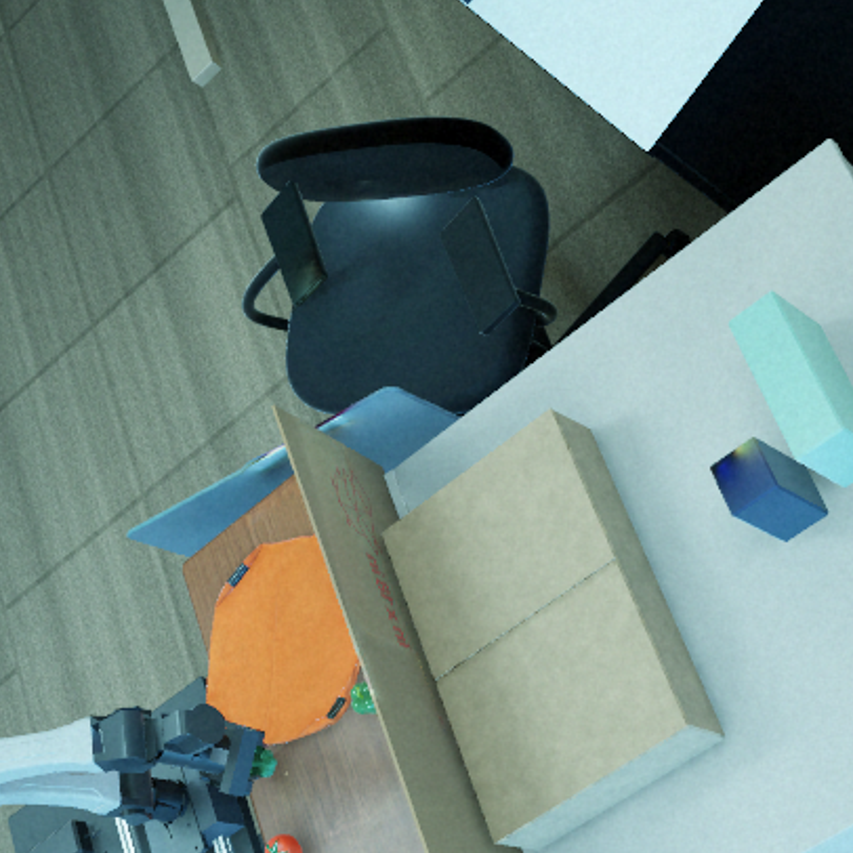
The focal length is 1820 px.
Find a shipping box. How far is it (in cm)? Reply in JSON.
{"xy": [570, 576], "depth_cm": 240.9}
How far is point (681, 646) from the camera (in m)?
2.387
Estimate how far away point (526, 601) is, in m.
2.445
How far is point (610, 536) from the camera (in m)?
2.398
